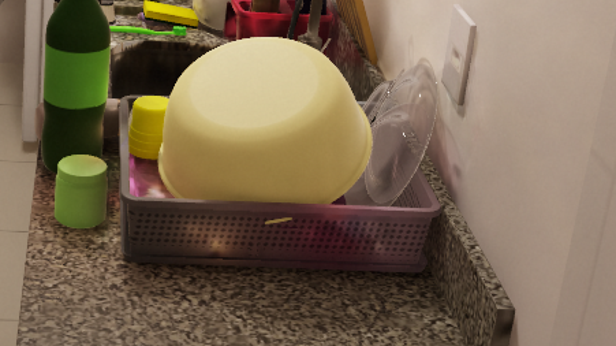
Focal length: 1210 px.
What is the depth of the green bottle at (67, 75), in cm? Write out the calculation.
Real size: about 9.8 cm
Opposite edges: (44, 74), (109, 77)
Size in the image = sqrt((109 - 44)^2 + (77 - 74)^2) = 65 px
Depth = focal length * real size / size in the image = 1210 * 9.8 / 65 = 182.4 cm
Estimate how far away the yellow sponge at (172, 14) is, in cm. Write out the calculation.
Real size: about 12.0 cm
Opposite edges: (142, 9), (199, 20)
Size in the image = sqrt((199 - 142)^2 + (20 - 9)^2) = 58 px
Depth = focal length * real size / size in the image = 1210 * 12.0 / 58 = 250.3 cm
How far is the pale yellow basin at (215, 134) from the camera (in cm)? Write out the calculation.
Real size: about 28.8 cm
Opposite edges: (165, 115), (368, 123)
Size in the image = sqrt((368 - 165)^2 + (123 - 115)^2) = 203 px
Depth = focal length * real size / size in the image = 1210 * 28.8 / 203 = 171.7 cm
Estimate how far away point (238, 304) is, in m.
1.555
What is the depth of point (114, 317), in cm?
150.7
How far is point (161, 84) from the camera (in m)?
2.477
